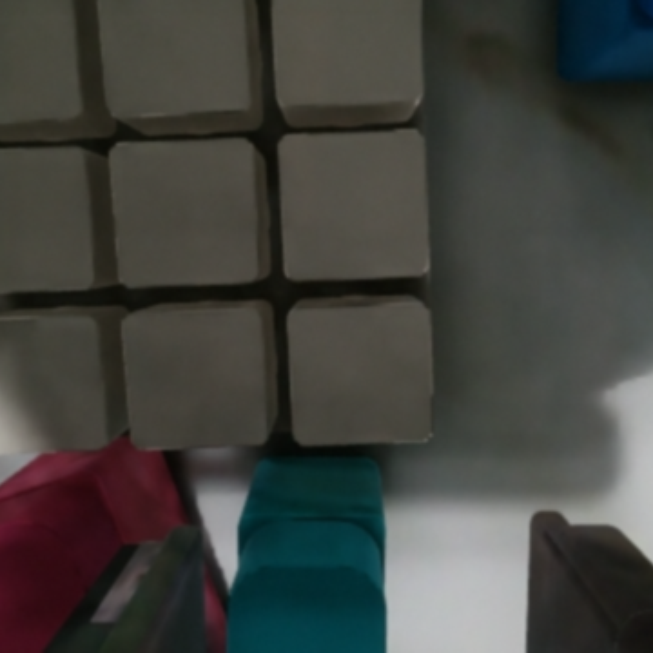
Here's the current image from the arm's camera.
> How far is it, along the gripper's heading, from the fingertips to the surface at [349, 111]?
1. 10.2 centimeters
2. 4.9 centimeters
2
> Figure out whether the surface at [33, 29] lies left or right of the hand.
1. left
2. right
1
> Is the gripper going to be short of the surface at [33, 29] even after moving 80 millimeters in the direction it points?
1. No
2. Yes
1
